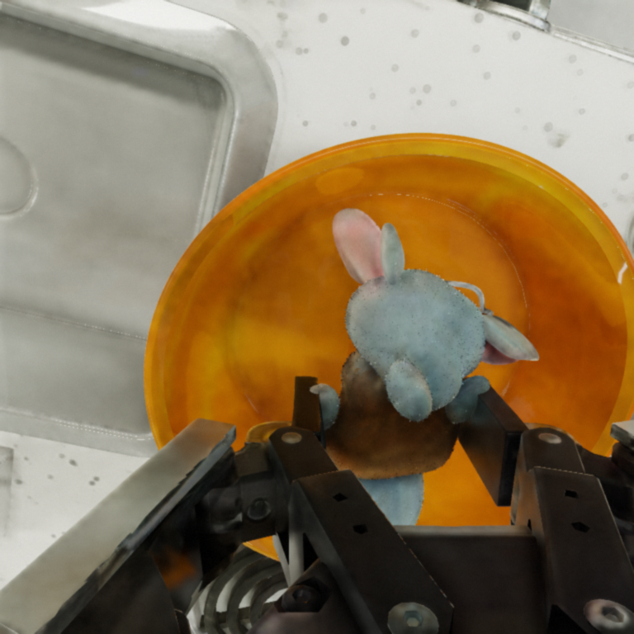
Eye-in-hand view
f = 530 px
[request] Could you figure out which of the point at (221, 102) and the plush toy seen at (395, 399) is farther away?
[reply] point at (221, 102)
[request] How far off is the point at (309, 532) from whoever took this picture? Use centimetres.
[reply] 9.4
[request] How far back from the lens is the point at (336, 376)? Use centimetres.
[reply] 21.4
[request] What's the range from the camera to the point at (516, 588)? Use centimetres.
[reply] 8.1
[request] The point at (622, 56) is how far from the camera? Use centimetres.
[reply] 30.9
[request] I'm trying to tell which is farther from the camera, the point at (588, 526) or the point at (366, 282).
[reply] point at (366, 282)
